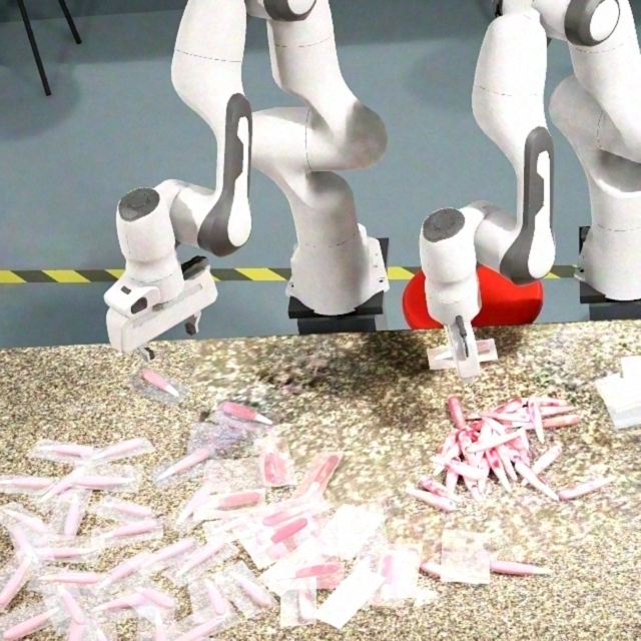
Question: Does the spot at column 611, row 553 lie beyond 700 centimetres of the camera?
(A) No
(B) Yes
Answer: A

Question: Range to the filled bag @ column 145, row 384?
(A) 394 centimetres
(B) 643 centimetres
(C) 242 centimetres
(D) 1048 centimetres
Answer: A

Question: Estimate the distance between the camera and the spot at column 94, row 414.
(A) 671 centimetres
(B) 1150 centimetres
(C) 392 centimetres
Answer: C

